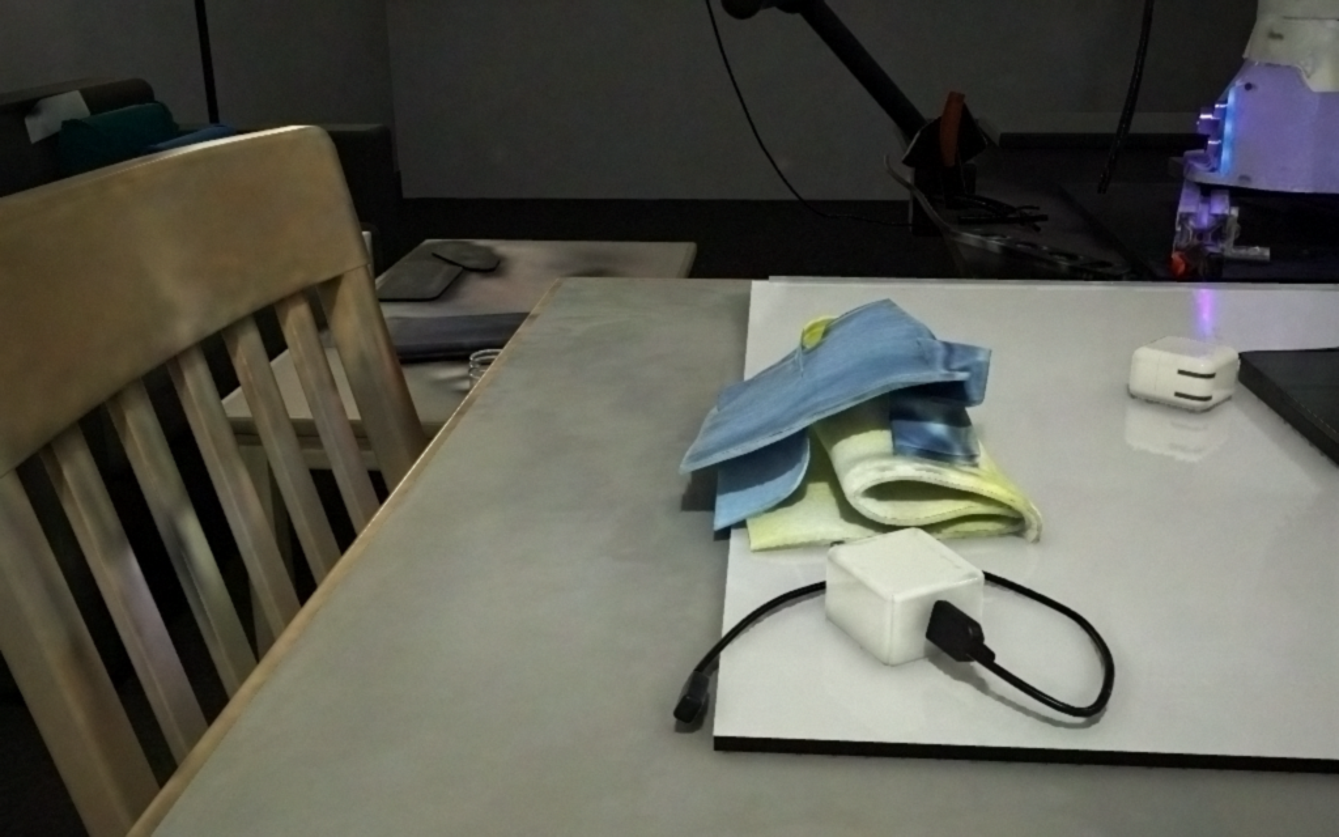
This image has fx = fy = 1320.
Input: Before the grasp: does the white charger at (1197, 366) fit within a 4 centimetres grip aperture?
Output: Nope
Input: hey which is further back, the charger cable at (1031, 594) or the blue cloth at (764, 404)
Output: blue cloth
